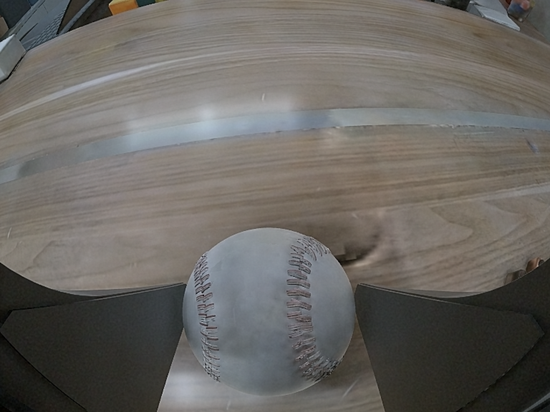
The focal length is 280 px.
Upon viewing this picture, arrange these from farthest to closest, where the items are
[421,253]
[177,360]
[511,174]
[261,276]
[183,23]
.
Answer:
1. [183,23]
2. [511,174]
3. [421,253]
4. [177,360]
5. [261,276]

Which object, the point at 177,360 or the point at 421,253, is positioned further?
the point at 421,253

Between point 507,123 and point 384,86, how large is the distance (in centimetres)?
14.7

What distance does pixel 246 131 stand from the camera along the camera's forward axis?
19.7 centimetres

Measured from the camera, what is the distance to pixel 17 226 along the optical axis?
0.167 metres

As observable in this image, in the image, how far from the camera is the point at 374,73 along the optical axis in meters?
0.226

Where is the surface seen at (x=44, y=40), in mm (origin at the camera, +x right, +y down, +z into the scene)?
(-474, -341, 359)

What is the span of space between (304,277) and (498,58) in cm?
42.1

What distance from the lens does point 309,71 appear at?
8.85 inches

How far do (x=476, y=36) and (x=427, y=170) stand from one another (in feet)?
1.014

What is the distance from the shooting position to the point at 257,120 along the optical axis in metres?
0.201

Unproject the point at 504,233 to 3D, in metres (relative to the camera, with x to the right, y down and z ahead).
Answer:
(0.179, 0.022, 0.165)

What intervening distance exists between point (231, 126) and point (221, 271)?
0.136 m

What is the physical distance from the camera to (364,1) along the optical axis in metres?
0.293

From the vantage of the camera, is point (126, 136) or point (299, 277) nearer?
point (299, 277)

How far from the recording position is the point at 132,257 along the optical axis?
0.160m

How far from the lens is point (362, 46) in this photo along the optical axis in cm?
24.4
